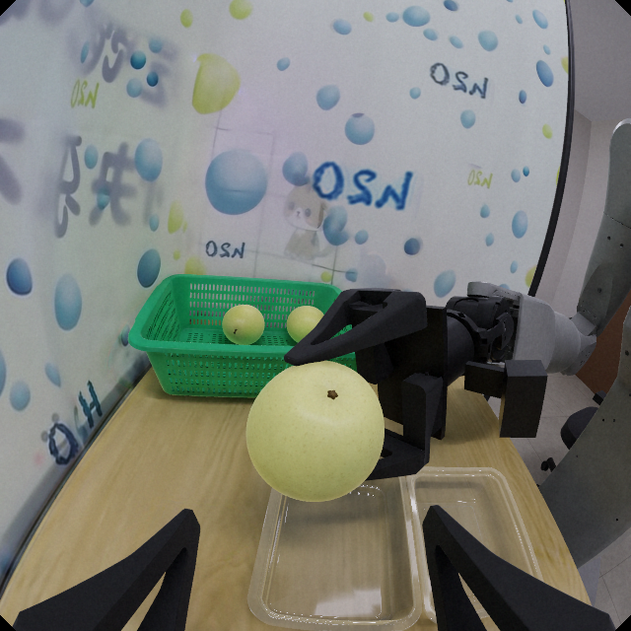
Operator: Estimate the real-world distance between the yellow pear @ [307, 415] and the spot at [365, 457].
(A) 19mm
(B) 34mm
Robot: B
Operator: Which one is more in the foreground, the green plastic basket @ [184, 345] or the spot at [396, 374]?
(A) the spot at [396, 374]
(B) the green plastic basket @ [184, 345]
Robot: A
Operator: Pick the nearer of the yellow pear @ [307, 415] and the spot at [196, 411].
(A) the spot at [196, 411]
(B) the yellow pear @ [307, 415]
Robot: B
